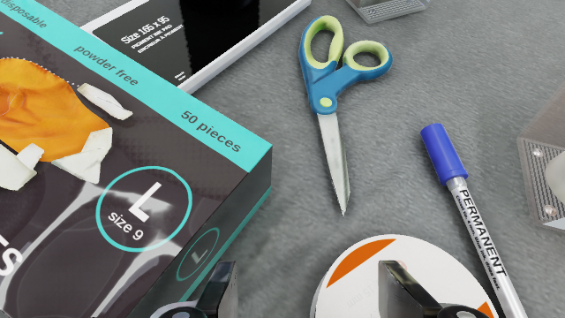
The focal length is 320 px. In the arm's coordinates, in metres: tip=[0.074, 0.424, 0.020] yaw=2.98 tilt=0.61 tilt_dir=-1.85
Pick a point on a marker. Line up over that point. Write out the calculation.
Marker: pixel (483, 240)
Going straight down, the gripper lands at: (288, 307)
Gap right in the picture ≈ 0.123 m
Gap up in the picture ≈ 0.038 m
Picture right, in the arm's axes = (cos(yaw), sin(yaw)) = (cos(2.98), sin(2.98)) = (-0.987, 0.161)
Picture up, in the arm's axes = (-sin(yaw), cos(yaw)) = (-0.161, -0.987)
Move = gap right × picture right + gap up × picture up = 0.123 × (-0.987, 0.161) + 0.038 × (-0.161, -0.987) = (-0.128, -0.018) m
Target = tip + move = (0.074, 0.424) + (-0.128, -0.018) = (-0.054, 0.406) m
Length of the move = √((-0.128)² + (-0.018)²) = 0.129 m
Already lined up (within 0.02 m)? 0.129 ≥ 0.02, so no
